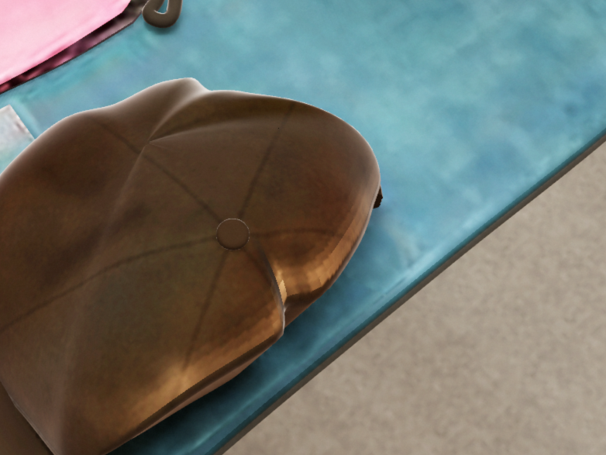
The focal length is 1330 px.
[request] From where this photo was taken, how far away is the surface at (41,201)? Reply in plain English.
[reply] Depth: 59.4 cm.
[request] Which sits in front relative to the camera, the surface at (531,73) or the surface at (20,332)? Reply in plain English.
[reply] The surface at (20,332), I think.
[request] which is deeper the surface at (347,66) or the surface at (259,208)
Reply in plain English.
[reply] The surface at (347,66), by depth.
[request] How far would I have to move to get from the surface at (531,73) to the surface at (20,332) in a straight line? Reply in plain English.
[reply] ~31.3 cm
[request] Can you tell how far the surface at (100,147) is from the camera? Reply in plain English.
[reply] 59.1 cm or so.
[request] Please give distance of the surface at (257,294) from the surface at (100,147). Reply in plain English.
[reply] About 10.7 cm apart.
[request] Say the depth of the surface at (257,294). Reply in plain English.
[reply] I'd say 54.4 cm.
